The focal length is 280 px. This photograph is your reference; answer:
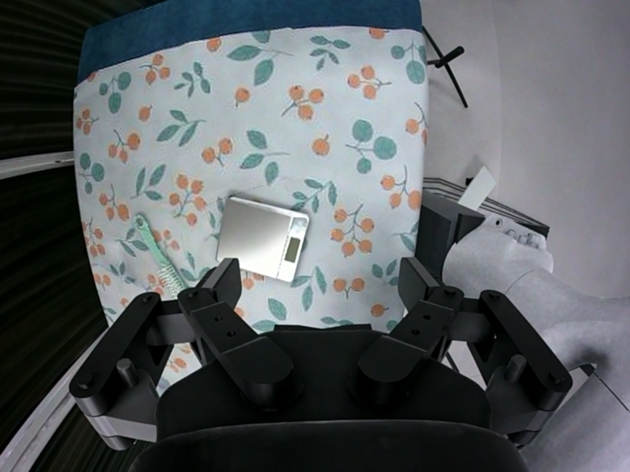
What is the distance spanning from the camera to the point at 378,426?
0.081ft

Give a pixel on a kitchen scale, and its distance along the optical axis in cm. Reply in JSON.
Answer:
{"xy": [275, 239], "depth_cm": 39.4}

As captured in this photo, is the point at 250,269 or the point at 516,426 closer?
the point at 516,426

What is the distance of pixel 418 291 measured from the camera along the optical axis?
11.6 cm

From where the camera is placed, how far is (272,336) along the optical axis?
0.261 ft

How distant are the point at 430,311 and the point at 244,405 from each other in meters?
0.059

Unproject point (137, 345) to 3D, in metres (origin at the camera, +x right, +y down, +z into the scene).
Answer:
(-0.057, 0.035, 0.073)

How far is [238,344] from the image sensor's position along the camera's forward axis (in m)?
0.066

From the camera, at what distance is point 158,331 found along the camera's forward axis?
9.4cm

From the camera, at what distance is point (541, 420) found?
0.047m

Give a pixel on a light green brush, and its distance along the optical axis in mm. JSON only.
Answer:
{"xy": [150, 242], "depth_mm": 412}

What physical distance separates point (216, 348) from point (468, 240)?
413mm

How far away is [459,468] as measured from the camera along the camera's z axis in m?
0.019

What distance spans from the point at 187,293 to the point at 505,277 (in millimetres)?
342

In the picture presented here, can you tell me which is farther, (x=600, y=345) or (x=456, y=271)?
(x=456, y=271)

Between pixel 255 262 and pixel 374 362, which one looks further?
pixel 255 262

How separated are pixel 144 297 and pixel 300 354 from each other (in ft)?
0.214

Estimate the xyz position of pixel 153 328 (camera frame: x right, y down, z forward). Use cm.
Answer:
(-6.3, 3.6, 9.3)

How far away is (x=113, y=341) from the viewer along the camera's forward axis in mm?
67
